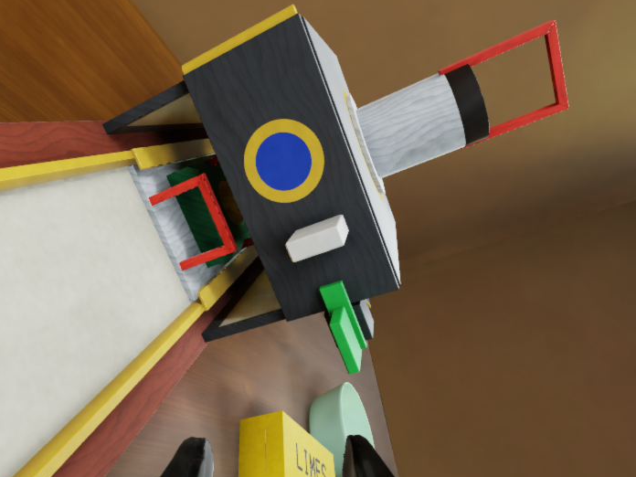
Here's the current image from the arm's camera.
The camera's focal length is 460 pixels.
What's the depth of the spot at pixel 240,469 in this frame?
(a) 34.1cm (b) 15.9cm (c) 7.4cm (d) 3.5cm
a
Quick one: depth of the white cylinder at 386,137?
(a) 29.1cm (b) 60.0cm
a
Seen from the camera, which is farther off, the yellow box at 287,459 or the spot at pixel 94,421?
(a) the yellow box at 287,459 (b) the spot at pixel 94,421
a
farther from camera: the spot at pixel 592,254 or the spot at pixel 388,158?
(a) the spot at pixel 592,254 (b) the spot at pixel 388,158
a
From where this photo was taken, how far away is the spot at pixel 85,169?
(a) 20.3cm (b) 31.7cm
a
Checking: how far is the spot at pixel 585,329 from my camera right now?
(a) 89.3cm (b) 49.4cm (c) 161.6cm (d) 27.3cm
a
